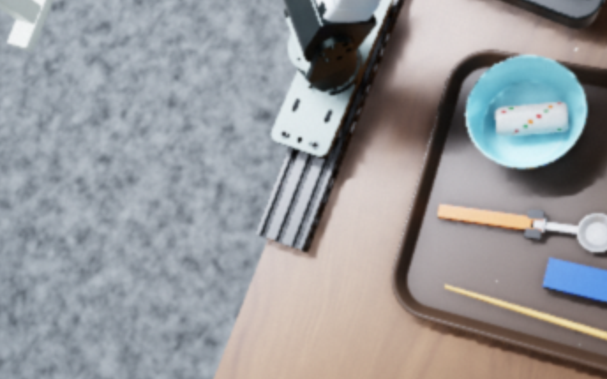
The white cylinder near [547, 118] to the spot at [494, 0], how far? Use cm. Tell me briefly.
Roughly 16.7cm in a straight line.
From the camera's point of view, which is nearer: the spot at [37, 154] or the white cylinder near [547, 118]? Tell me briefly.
The white cylinder near [547, 118] is closer.
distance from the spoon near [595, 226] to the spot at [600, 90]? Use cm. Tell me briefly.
Estimated: 14.5cm.
